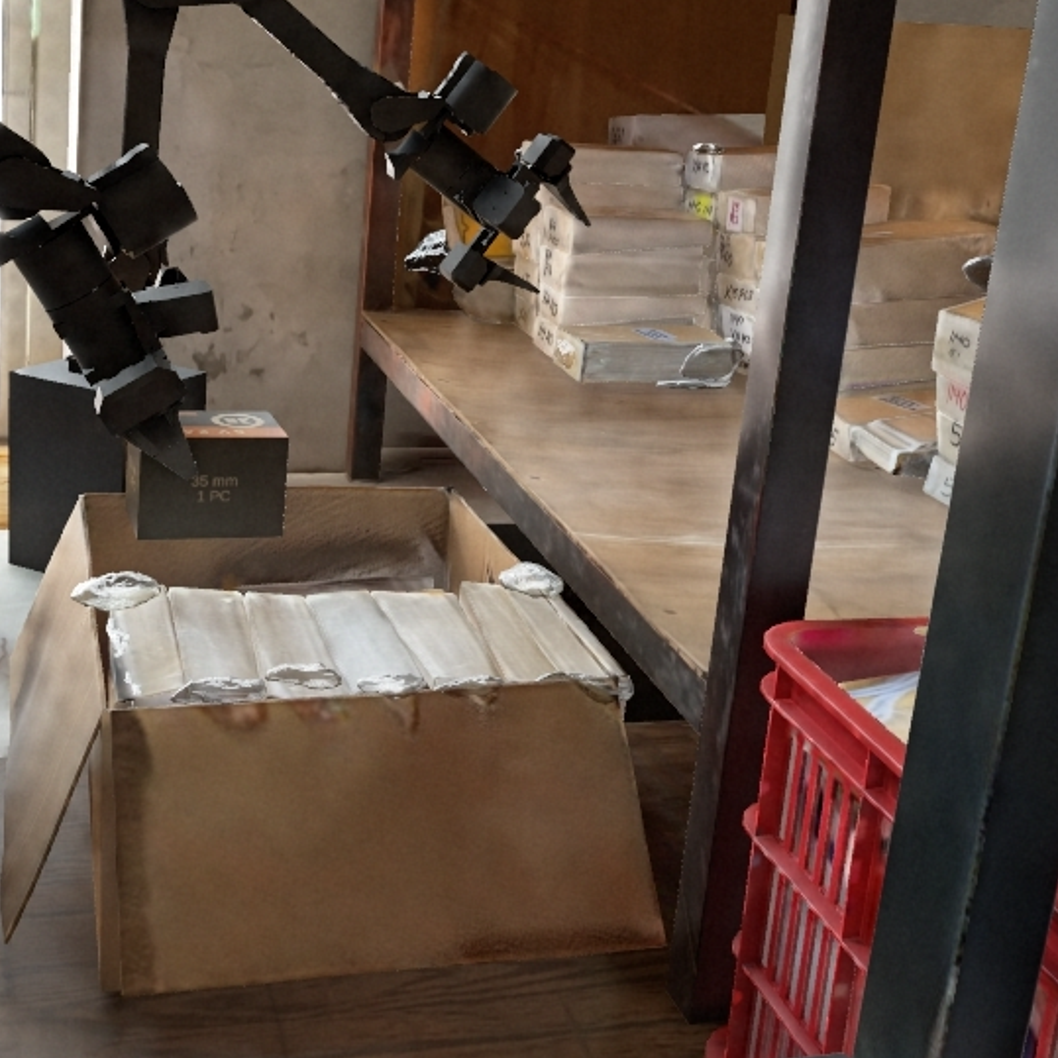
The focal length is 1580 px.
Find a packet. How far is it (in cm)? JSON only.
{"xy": [150, 613], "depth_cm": 103.9}
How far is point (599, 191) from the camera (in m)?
1.884
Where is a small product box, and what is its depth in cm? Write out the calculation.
Position in the image: (159, 511)
Opposite edges: (125, 475), (286, 475)
Apparent size = 286 - 125 = 161 px
True size ≈ 12.7 cm
Distance from the camera = focal length × true size / apparent size = 1580 × 12.7 / 161 = 124.6 cm
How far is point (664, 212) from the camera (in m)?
1.864
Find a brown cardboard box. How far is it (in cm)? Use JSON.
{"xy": [358, 852], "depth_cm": 91.3}
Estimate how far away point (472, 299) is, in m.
1.969
